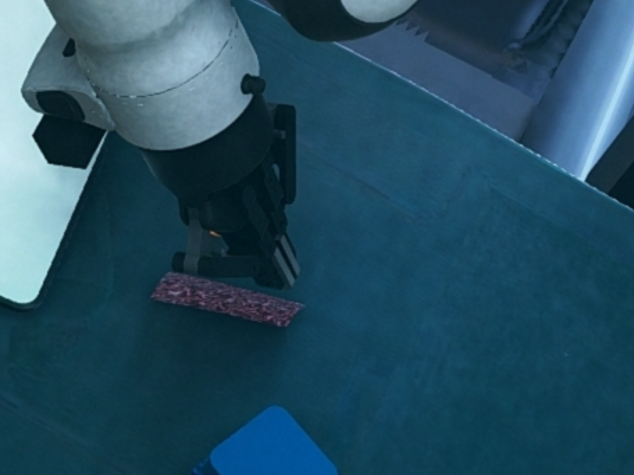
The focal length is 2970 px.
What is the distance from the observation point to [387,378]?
1854 mm

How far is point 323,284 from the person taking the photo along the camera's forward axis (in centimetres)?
187.1

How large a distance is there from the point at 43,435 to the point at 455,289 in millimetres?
293

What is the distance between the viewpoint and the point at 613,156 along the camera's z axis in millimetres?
2249

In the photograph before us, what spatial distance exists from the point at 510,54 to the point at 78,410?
1.726ft

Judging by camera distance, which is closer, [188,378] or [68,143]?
[68,143]

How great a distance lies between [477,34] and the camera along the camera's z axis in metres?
2.151

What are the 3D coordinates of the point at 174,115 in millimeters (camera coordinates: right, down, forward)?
(-76, -65, 1579)

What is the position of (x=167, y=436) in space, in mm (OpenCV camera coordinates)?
(-90, 121, 1795)

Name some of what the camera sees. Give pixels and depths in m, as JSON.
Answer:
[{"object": "playing card", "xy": [182, 286], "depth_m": 1.814}]

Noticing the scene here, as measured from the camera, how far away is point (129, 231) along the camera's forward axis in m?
1.849

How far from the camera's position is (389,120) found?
6.361 ft

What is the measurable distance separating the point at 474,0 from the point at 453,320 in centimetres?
32.5

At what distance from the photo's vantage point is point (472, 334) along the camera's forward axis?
188.5 centimetres

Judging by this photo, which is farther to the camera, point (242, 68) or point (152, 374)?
point (152, 374)

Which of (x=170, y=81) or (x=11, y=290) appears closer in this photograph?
(x=170, y=81)

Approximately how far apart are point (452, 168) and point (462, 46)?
246mm

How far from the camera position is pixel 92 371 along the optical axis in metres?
1.800
